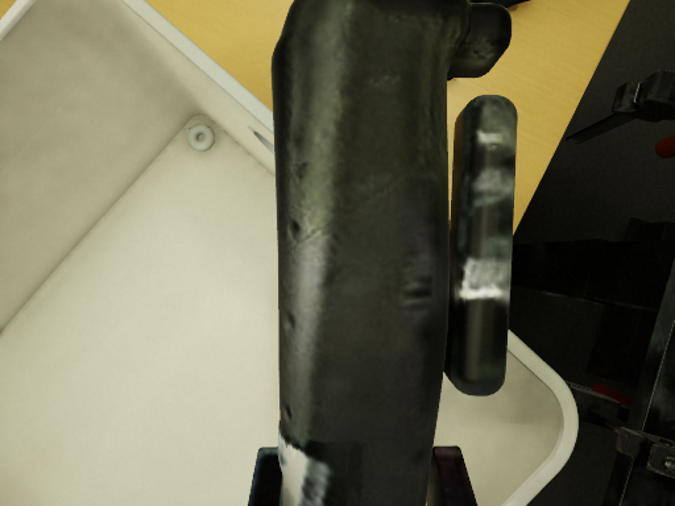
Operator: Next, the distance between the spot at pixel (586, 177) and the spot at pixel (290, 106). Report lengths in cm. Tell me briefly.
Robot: About 114.7 cm apart.
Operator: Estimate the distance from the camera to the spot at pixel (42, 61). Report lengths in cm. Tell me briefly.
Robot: Depth: 20.4 cm.
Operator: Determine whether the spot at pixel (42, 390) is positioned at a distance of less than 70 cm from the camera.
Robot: yep
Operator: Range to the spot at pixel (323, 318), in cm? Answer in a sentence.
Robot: It's roughly 9.6 cm from the lens.
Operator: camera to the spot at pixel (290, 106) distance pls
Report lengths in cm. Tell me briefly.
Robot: Looks like 9.9 cm.
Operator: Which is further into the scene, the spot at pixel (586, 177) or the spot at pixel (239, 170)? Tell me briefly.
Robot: the spot at pixel (586, 177)
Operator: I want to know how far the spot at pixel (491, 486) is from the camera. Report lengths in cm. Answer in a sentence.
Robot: That's 18.5 cm.
